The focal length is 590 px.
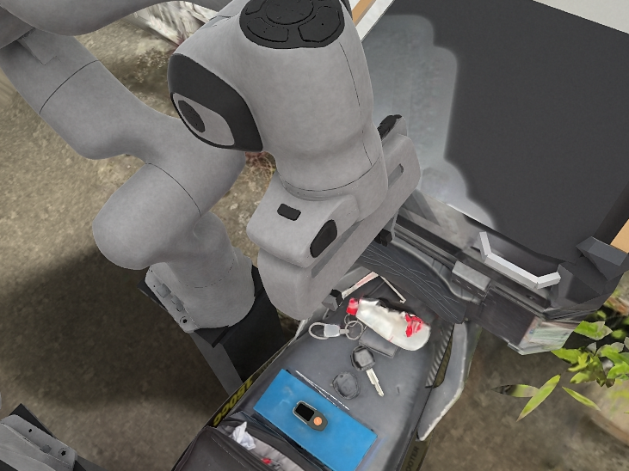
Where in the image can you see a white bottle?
[401, 322]

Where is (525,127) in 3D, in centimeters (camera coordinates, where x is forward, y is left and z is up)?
(67.2, -23.2, 11.9)

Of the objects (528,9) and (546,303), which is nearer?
(546,303)

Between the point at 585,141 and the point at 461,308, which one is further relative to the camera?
the point at 461,308

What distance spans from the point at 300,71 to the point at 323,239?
14.1cm

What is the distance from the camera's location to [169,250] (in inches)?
31.65

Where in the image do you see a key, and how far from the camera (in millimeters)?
(360, 352), 974 millimeters

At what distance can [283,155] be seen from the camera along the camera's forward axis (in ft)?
1.487

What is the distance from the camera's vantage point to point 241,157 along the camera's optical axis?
844 millimetres

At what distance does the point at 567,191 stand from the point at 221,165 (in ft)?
1.423

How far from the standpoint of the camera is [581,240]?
2.010 feet

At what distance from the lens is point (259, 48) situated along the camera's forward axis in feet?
1.250

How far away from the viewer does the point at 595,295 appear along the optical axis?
24.13 inches

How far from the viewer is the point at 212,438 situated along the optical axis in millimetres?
827

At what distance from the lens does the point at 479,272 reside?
667 mm

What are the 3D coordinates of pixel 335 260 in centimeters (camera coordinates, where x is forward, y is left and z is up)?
(52.9, -1.8, -2.3)

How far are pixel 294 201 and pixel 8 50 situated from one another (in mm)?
489

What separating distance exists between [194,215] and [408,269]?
0.300 metres

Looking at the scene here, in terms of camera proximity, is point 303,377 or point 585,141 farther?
point 303,377
